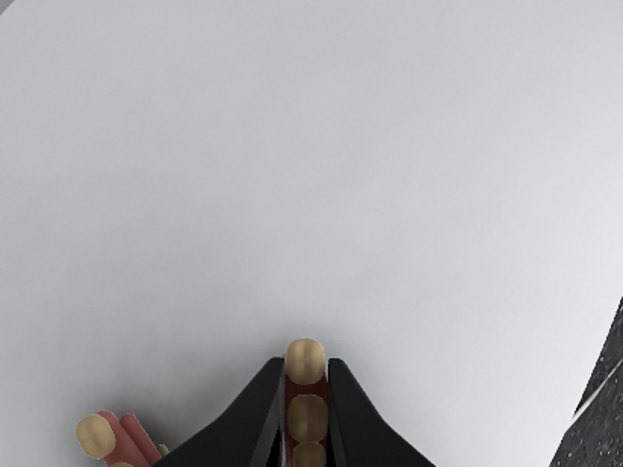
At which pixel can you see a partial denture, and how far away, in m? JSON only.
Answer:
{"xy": [303, 440], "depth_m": 0.102}

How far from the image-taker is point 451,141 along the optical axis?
144 mm

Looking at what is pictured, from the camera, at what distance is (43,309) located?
0.130 metres

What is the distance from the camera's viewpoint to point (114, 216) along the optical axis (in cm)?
13.7

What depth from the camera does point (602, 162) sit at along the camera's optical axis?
0.143 meters

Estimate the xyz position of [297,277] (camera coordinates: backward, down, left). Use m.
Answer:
(-0.132, 0.011, 0.004)

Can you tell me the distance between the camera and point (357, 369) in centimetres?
12.5

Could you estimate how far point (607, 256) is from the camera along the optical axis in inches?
5.28

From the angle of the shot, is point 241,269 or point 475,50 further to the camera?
point 475,50

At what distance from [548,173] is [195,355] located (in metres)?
0.113

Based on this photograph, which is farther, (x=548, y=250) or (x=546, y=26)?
(x=546, y=26)

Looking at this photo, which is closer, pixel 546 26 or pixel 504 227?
pixel 504 227

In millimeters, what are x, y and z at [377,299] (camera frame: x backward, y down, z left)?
(-131, 17, -17)

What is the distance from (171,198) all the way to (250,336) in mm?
44

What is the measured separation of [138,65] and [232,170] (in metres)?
0.050

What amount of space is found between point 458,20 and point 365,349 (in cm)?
11.2

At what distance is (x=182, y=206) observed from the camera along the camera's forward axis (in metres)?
0.138

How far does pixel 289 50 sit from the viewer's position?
6.05 inches
